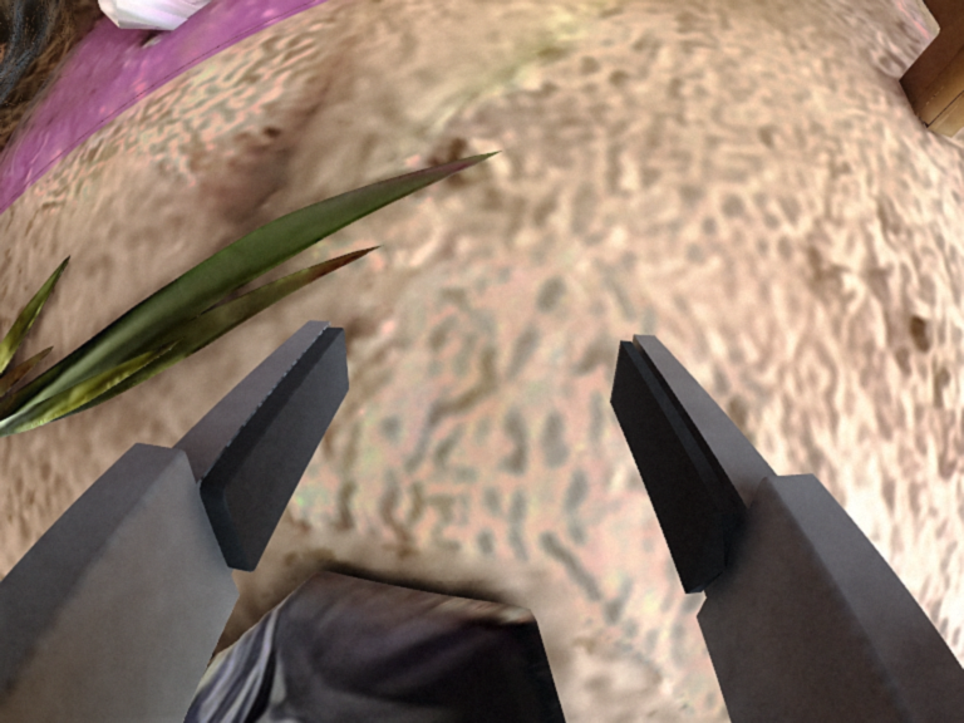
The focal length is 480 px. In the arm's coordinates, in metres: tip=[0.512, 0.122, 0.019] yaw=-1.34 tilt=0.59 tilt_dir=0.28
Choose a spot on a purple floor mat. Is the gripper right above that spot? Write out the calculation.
Purple floor mat: at (107, 49)
Spot straight below the gripper: (490, 405)
Gap right in the picture ≈ -0.299 m
Gap up in the picture ≈ 0.246 m
Picture right, in the arm's axes = (cos(yaw), sin(yaw)) = (cos(-1.34), sin(-1.34)) = (0.229, -0.973)
Picture up, in the arm's axes = (-sin(yaw), cos(yaw)) = (0.973, 0.229)
Move = gap right · picture right + gap up · picture up = -0.299 · (0.229, -0.973) + 0.246 · (0.973, 0.229) = (0.171, 0.347) m
Goal = tip + move = (0.512, 0.122) + (0.171, 0.347) = (0.683, 0.469) m
Distance to move = √(0.171² + 0.347²) = 0.387 m
Lined up (within 0.02 m)? 0.387 ≥ 0.02, so no
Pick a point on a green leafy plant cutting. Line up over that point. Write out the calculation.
Green leafy plant cutting: at (161, 330)
Spot straight below the gripper: (490, 405)
Gap right in the picture ≈ -0.150 m
Gap up in the picture ≈ 0.024 m
Picture right, in the arm's axes = (cos(yaw), sin(yaw)) = (cos(-1.34), sin(-1.34)) = (0.229, -0.973)
Picture up, in the arm's axes = (-sin(yaw), cos(yaw)) = (0.973, 0.229)
Move = gap right · picture right + gap up · picture up = -0.150 · (0.229, -0.973) + 0.024 · (0.973, 0.229) = (-0.011, 0.151) m
Goal = tip + move = (0.512, 0.122) + (-0.011, 0.151) = (0.501, 0.273) m
Distance to move = √((-0.011)² + 0.151²) = 0.151 m
Already lined up (within 0.02 m)? 0.151 ≥ 0.02, so no
